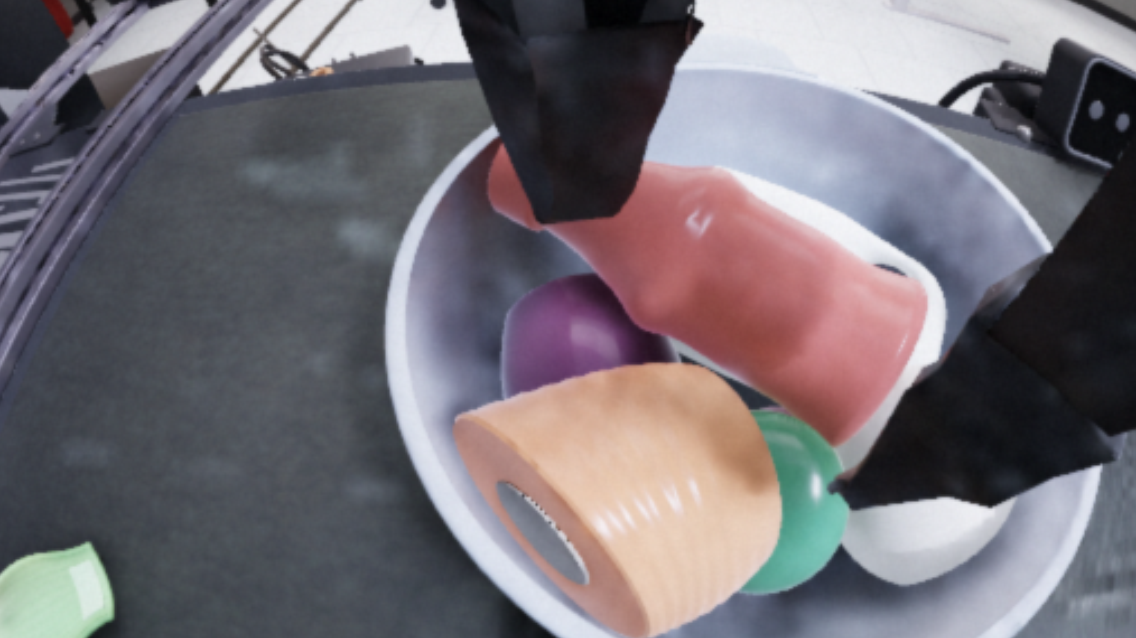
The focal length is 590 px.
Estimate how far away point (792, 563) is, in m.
0.079
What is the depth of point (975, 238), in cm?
9.6
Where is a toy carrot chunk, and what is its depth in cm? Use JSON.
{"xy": [617, 482], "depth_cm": 5.8}
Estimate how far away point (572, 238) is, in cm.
9.8
